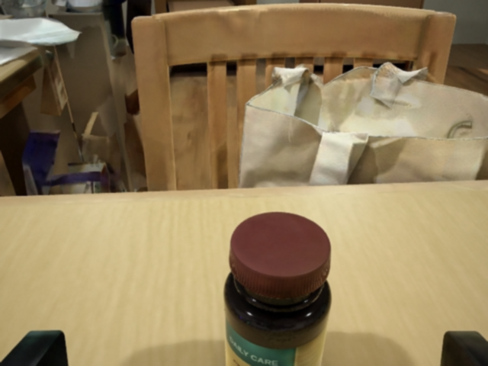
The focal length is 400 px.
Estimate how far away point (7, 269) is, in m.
0.277
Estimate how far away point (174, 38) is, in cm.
57.0
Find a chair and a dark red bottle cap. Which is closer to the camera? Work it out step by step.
Chair: pixel (224, 33), depth ≈ 58.7 cm
Dark red bottle cap: pixel (280, 271), depth ≈ 14.7 cm
Comparison: 14.7 < 58.7
Answer: dark red bottle cap
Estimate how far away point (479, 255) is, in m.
0.292
